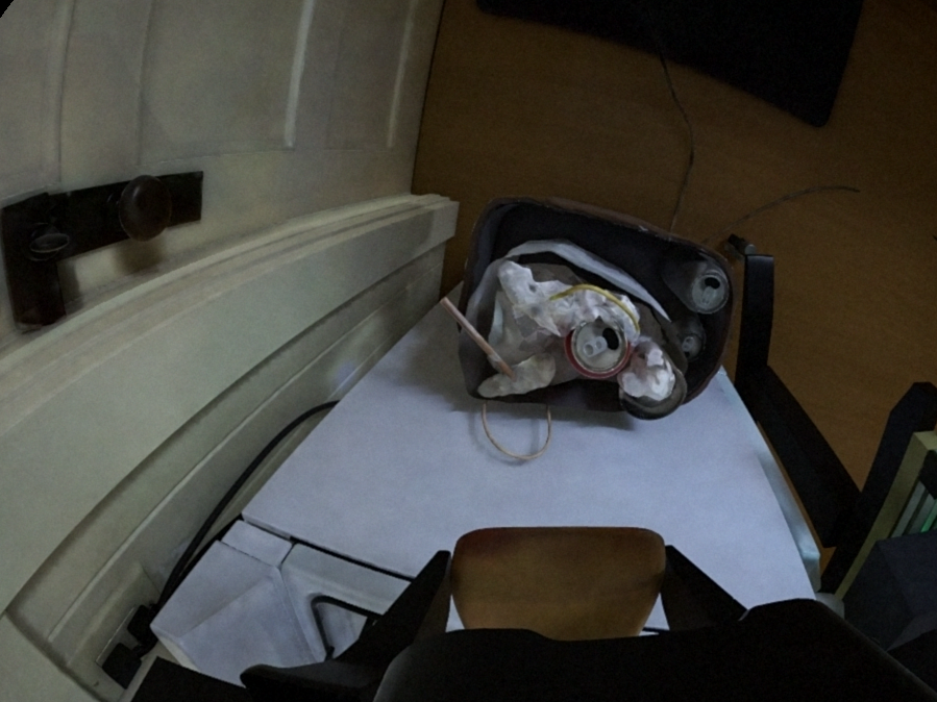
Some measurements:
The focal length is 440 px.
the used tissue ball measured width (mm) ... 55
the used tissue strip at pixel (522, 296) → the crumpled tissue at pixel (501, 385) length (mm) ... 119
